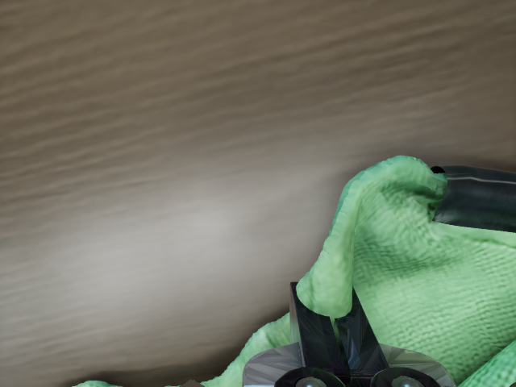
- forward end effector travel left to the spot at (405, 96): 1.3 cm
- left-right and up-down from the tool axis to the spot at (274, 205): 1.1 cm left, 2.6 cm up
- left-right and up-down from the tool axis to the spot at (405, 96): 2.3 cm right, 5.6 cm up
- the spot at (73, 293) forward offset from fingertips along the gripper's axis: 1.4 cm
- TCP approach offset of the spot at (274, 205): 1.4 cm
